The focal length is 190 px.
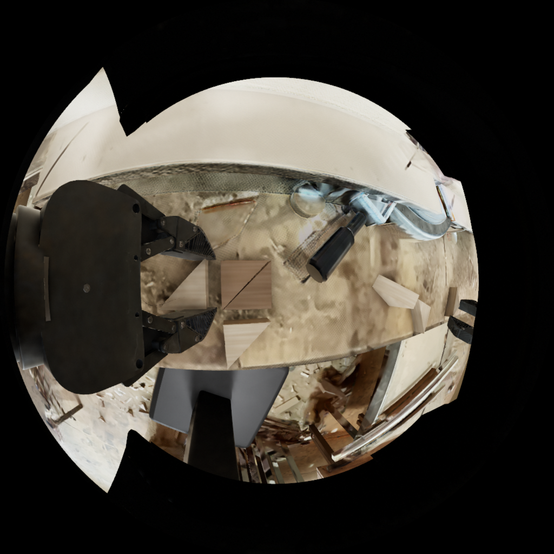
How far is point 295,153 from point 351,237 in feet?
0.334

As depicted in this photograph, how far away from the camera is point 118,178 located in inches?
4.58

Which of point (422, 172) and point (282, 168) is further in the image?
point (422, 172)

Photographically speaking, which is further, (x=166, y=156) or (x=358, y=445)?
(x=358, y=445)

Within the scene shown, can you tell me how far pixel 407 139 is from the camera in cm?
19.8

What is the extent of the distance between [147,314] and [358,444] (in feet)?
3.457

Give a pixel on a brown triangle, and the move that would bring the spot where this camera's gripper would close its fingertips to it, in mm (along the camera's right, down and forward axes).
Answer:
[234,276], offset (31, -8, -3)

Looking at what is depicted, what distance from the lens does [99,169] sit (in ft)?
0.336

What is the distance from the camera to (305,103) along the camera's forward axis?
0.154 meters

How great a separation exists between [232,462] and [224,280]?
0.574 metres

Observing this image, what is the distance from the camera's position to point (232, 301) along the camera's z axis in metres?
0.187

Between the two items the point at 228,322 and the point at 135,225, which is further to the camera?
the point at 228,322

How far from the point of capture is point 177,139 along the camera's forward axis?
12.2cm

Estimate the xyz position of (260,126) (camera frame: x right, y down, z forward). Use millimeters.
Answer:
(-15, -140, 141)

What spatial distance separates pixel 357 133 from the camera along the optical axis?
170 mm

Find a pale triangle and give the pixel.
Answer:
[197,294]

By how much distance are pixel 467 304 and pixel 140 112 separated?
0.534 meters

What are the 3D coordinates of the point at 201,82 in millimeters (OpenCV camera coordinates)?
(-6, -15, 9)

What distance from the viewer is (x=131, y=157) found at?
0.112 meters
